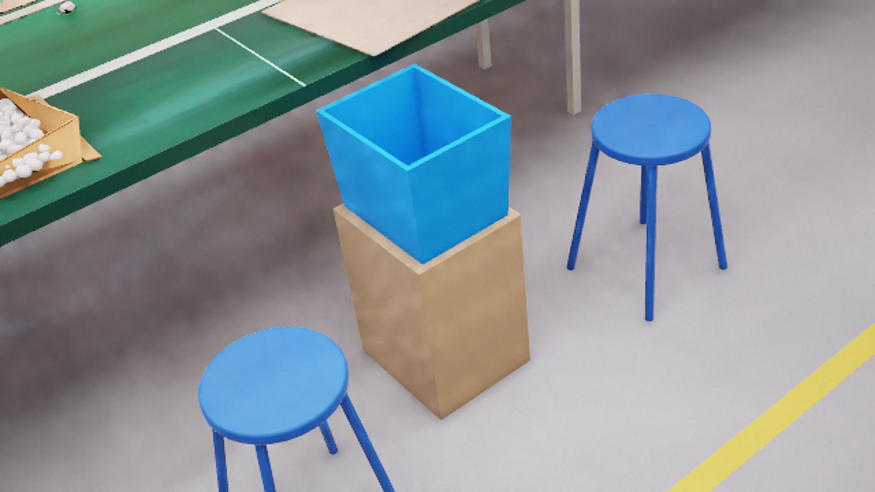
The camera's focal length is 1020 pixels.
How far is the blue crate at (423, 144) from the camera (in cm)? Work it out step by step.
True size ≈ 39.9 cm
Opposite edges: (387, 76), (465, 240)
Size in pixels = √((465 − 387)² + (240 − 76)²) = 182 px
Depth = focal length × true size / size in pixels = 1020 × 39.9 / 182 = 223.6 cm
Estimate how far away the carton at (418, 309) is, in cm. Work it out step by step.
True size ≈ 41.7 cm
Opposite edges: (355, 314), (526, 302)
Size in pixels = √((526 − 355)² + (314 − 302)²) = 171 px
Depth = focal length × true size / size in pixels = 1020 × 41.7 / 171 = 248.7 cm
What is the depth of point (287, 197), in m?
3.12
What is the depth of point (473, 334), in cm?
228.3
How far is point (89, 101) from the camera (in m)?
2.14
